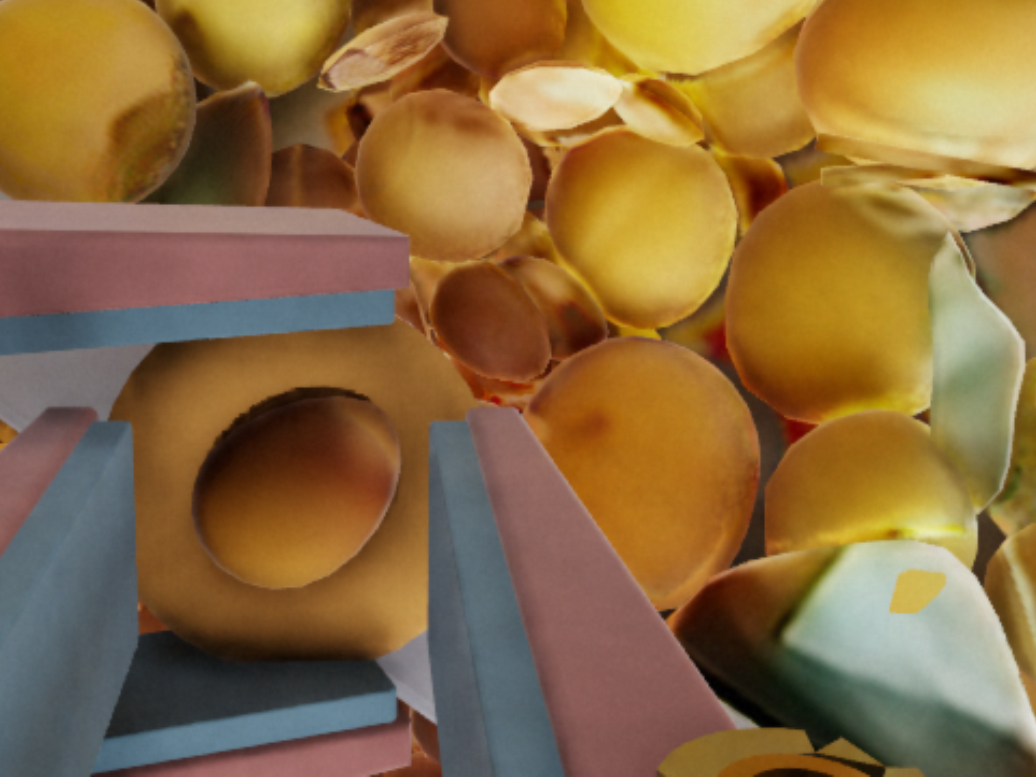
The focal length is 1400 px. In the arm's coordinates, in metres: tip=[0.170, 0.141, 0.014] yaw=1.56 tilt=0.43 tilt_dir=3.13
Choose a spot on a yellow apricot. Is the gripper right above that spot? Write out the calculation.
Yellow apricot: pixel (59, 97)
Where the gripper would land: (286, 547)
Error right in the picture ≈ -0.037 m
Error up in the picture ≈ 0.068 m
Picture right, in the arm's axes = (cos(yaw), sin(yaw)) = (cos(1.56), sin(1.56)) = (0.011, 1.000)
Picture up, in the arm's axes = (-sin(yaw), cos(yaw)) = (-1.000, 0.011)
Move = error right · picture right + error up · picture up = -0.037 · (0.011, 1.000) + 0.068 · (-1.000, 0.011) = (-0.068, -0.036) m
New position = tip + move = (0.170, 0.141) + (-0.068, -0.036) = (0.102, 0.105) m
Distance to move = √((-0.068)² + (-0.036)²) = 0.077 m
Lined up (within 0.02 m)? 0.077 ≥ 0.02, so no
